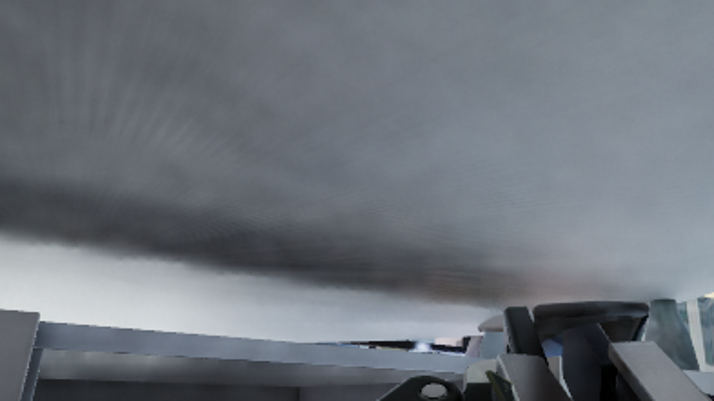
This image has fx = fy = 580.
How much more remote from the camera is the surface at column 509, row 331 than the surface at column 565, row 309?
Answer:
0.045 metres
Depth-wise, which is further back, the surface at column 593, row 331 or the surface at column 638, row 385?
Answer:
The surface at column 593, row 331
Judging from the image, how far is the surface at column 638, row 385 from the surface at column 580, row 396?
Answer:
0.046 metres
Need the farther of the surface at column 665, row 320 and the surface at column 580, row 396 from the camera.
Answer:
The surface at column 665, row 320
From where this photo was taken, how far away is the surface at column 287, row 391?
Answer:
0.551 metres
